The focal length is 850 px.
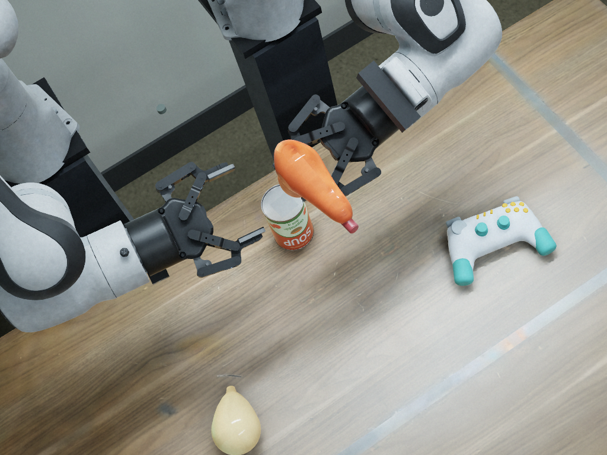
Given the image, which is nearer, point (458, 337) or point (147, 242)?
point (147, 242)

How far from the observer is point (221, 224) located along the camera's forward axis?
4.595 ft

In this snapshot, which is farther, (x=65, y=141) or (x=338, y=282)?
(x=65, y=141)

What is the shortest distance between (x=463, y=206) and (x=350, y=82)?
1.316 m

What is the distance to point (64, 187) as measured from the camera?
1.536m

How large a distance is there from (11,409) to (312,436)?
0.476 m

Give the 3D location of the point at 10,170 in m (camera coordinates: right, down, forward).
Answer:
(-0.510, -0.099, 1.472)

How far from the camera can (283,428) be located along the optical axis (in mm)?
1221

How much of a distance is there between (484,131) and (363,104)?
0.392m

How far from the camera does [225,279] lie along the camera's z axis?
1.351m

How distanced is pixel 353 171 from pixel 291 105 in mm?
370

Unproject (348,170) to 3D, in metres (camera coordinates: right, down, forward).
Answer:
(0.075, -0.095, 1.408)

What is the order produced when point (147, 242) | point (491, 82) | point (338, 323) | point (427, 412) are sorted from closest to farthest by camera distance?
point (147, 242), point (427, 412), point (338, 323), point (491, 82)

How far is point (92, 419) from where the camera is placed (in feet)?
4.192

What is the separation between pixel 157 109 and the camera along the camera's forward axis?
2242 mm

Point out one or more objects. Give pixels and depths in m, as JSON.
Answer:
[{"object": "cream teardrop-shaped toy", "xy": [232, 414], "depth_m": 1.173}, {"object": "white gaming controller", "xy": [467, 234], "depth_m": 1.265}]

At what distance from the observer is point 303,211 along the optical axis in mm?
1285

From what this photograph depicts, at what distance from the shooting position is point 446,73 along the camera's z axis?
3.556 feet
